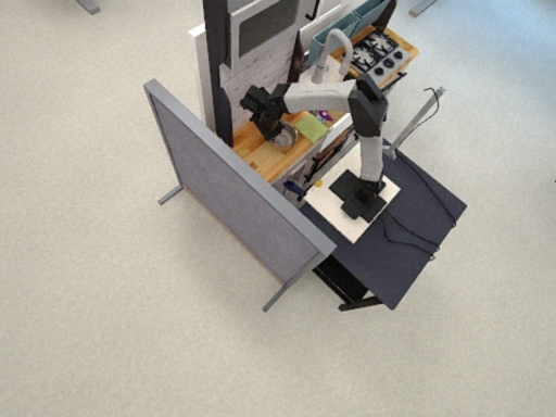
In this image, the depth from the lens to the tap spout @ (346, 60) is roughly 106 centimeters.
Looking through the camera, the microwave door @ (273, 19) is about 76 centimeters away.
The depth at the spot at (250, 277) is 144 centimeters.
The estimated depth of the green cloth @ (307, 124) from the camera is 117 centimeters.
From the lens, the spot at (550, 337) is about 153 centimeters away.
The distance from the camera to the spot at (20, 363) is 119 centimeters.
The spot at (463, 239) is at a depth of 168 centimeters.
